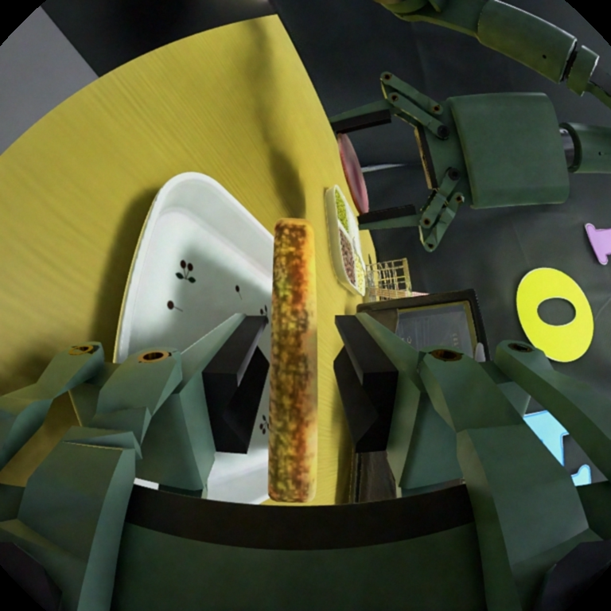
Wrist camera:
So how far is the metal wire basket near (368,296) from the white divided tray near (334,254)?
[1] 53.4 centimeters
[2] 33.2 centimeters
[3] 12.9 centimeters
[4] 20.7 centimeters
4
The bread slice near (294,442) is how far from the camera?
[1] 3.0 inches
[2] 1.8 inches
1
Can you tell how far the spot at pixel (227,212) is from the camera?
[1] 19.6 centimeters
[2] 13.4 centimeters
2
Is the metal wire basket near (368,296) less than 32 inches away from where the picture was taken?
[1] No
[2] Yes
2
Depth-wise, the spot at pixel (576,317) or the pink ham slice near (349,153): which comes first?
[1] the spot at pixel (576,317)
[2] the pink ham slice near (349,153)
2
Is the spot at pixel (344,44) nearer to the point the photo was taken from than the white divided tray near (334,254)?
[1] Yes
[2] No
2
